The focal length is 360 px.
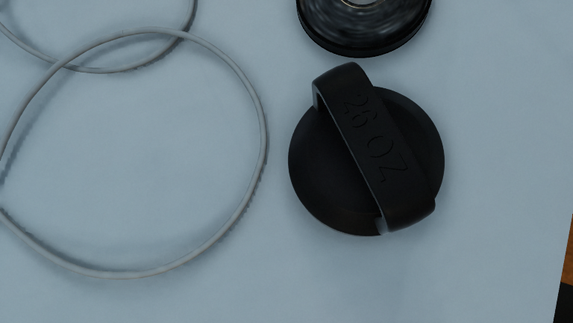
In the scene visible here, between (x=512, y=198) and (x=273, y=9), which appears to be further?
(x=273, y=9)

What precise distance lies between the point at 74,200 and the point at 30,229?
0.031 metres

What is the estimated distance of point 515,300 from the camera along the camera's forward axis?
16.7cm

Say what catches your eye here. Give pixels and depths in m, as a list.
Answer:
- thin cable [14,228]: 0.204 m

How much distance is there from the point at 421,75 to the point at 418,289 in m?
0.111

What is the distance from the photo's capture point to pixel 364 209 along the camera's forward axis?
16.0cm

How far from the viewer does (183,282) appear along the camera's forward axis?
0.620ft

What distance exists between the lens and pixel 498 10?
197 millimetres

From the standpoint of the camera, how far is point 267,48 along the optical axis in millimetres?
211

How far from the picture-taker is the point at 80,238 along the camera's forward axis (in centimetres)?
20.2

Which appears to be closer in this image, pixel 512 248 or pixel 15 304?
pixel 512 248

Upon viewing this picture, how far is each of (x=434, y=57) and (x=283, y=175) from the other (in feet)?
0.345

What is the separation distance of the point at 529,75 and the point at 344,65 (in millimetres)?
110

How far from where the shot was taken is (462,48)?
19.5 cm

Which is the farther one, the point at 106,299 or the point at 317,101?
the point at 106,299

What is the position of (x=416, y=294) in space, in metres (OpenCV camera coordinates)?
(0.063, 0.064, 0.173)

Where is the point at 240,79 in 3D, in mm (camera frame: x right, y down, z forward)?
(-26, -47, 206)

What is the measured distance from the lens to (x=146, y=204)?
201 mm
